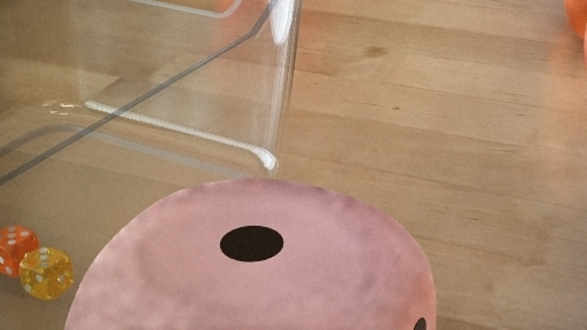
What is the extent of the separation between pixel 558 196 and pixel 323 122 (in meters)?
0.127

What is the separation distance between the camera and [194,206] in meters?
0.259

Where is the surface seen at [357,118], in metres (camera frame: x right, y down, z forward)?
(0.033, -0.024, 0.487)

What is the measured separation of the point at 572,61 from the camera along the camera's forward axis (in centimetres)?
54.8

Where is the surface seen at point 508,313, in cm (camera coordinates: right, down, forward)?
(7.8, 5.4, 34.5)

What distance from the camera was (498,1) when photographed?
2.096 ft

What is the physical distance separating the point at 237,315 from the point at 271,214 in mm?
43

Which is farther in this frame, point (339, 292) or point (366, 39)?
point (366, 39)

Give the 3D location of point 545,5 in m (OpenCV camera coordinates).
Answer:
(0.167, -0.106, 0.631)

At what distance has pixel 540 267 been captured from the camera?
14.57 inches

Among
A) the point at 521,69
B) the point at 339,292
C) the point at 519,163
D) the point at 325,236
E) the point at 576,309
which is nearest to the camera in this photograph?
the point at 339,292

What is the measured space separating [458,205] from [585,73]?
0.166 m

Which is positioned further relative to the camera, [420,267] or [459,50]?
[459,50]

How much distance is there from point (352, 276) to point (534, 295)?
0.485 feet

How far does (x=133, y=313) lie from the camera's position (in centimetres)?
22.2

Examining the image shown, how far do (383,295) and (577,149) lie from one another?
25.7 cm

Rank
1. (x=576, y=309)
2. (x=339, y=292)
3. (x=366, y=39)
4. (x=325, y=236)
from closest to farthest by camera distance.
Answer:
(x=339, y=292) → (x=325, y=236) → (x=576, y=309) → (x=366, y=39)

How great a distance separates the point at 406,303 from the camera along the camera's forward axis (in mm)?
235

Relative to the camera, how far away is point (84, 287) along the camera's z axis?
23.7cm

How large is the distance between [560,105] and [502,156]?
0.221 ft

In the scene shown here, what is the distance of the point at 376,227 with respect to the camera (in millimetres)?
250

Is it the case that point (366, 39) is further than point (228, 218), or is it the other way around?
point (366, 39)

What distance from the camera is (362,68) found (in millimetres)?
544
